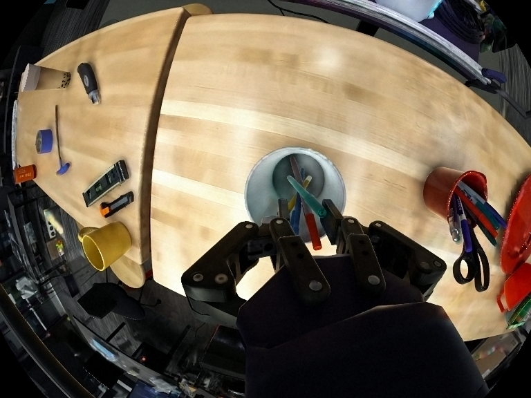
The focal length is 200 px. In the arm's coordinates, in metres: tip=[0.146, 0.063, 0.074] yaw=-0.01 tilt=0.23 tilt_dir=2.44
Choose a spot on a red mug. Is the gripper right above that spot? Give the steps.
Red mug: pixel (438, 191)
Going straight down, the gripper lands at: (304, 198)
Error right in the picture ≈ 0.201 m
Error up in the picture ≈ 0.009 m
Picture right, in the arm's axes = (cos(yaw), sin(yaw)) = (cos(-0.01), sin(-0.01)) = (1.000, -0.010)
Picture up, in the arm's axes = (-sin(yaw), cos(yaw)) = (0.010, 1.000)
Move = error right × picture right + error up × picture up = 0.201 × (1.000, -0.010) + 0.009 × (0.010, 1.000) = (0.201, 0.007) m
New position = tip + move = (0.146, 0.063) + (0.201, 0.007) = (0.347, 0.070) m
Length of the move = √(0.201² + 0.007²) = 0.201 m
Lined up (within 0.02 m)? 0.201 ≥ 0.02, so no
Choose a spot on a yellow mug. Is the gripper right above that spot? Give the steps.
Yellow mug: pixel (113, 239)
Going straight down, the gripper lands at: (304, 198)
Error right in the picture ≈ -0.381 m
Error up in the picture ≈ -0.128 m
Picture right, in the arm's axes = (cos(yaw), sin(yaw)) = (cos(-0.01), sin(-0.01)) = (1.000, -0.010)
Picture up, in the arm's axes = (-sin(yaw), cos(yaw)) = (0.010, 1.000)
Move = error right × picture right + error up × picture up = -0.381 × (1.000, -0.010) + (-0.128) × (0.010, 1.000) = (-0.382, -0.124) m
New position = tip + move = (0.146, 0.063) + (-0.382, -0.124) = (-0.236, -0.061) m
Length of the move = √((-0.382)² + (-0.124)²) = 0.402 m
Lined up (within 0.02 m)? 0.402 ≥ 0.02, so no
